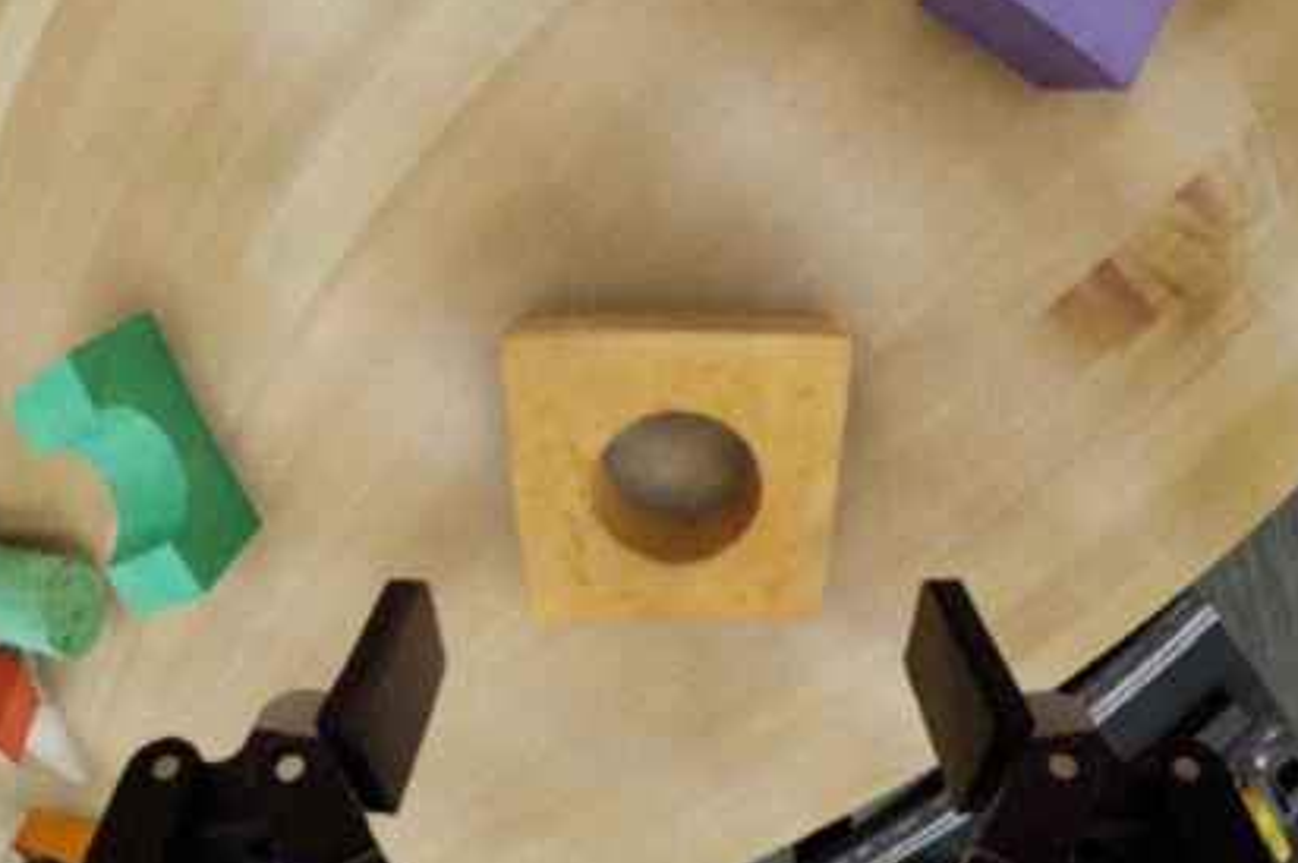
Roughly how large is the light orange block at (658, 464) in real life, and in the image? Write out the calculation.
True span: about 7.4 cm
Opposite edges: (511, 464), (840, 464)
Span in the image = 840 - 511 = 329 px
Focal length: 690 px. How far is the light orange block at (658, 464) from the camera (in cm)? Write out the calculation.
Depth = focal length * true span / span in the image = 690 * 7.4 / 329 = 15.5 cm
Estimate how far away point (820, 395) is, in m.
0.144
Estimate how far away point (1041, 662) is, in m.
0.214
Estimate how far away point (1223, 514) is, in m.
0.185
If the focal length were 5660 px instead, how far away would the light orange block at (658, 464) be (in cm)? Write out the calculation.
Depth = focal length * true span / span in the image = 5660 * 7.4 / 329 = 127.3 cm
